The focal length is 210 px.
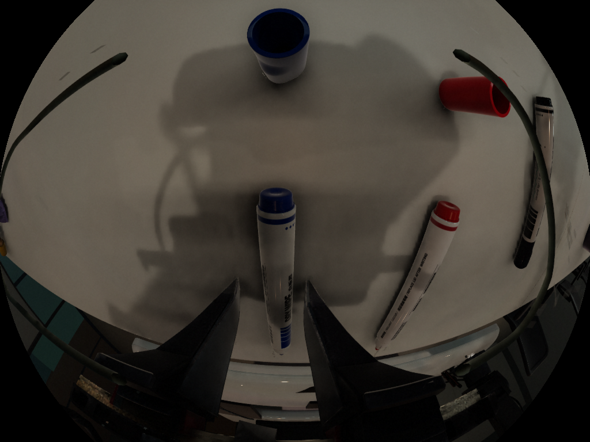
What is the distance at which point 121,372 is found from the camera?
31mm

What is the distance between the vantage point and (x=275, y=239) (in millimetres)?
78

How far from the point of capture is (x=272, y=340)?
0.395ft

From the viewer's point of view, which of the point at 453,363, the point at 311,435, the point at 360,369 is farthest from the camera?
the point at 311,435

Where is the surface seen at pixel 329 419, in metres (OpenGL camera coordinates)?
(0.013, -0.073, -0.050)

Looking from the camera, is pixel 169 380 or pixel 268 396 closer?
pixel 169 380

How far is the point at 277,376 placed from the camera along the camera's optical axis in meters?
0.220

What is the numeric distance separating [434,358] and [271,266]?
336 millimetres

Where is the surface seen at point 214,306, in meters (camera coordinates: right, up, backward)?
(-0.036, -0.038, -0.082)

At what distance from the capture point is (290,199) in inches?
2.98

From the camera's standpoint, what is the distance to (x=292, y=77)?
59 mm

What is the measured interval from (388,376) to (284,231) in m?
0.061

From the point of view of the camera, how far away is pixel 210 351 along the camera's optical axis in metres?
0.064

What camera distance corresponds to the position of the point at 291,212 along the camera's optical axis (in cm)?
7.6

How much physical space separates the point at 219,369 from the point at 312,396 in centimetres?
28.3

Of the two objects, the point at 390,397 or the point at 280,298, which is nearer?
the point at 390,397

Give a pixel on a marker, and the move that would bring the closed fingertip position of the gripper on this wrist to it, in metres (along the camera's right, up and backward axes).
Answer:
(274, 222), offset (0.005, 0.038, 0.036)

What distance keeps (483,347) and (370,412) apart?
45.9 cm
